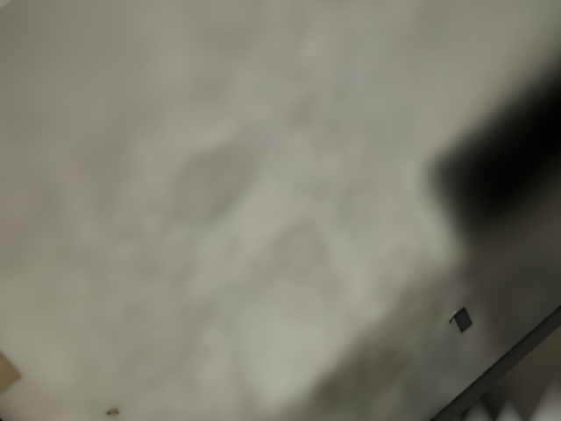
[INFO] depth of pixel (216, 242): 3.76 m
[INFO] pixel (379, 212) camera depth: 4.10 m
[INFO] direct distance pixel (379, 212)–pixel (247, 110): 0.79 m
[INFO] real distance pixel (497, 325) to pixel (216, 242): 1.59 m
